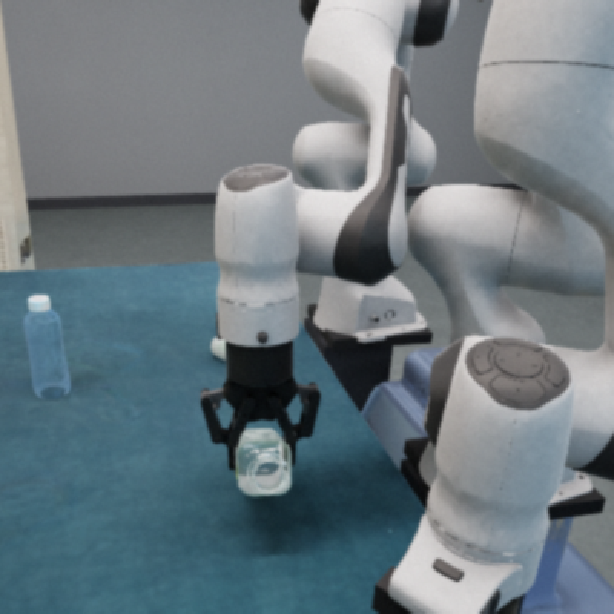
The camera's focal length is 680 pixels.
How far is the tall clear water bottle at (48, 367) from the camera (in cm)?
111.3
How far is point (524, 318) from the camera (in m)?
0.812
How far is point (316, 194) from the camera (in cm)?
75.0
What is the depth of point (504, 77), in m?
0.490
